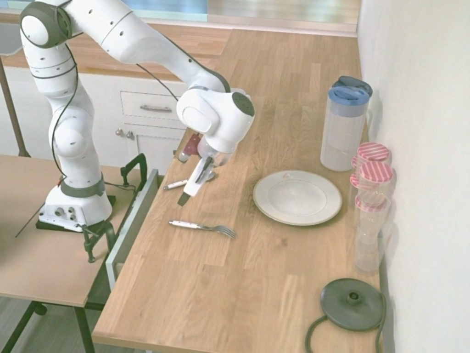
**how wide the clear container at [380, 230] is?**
7 cm

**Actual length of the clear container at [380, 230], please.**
15 cm

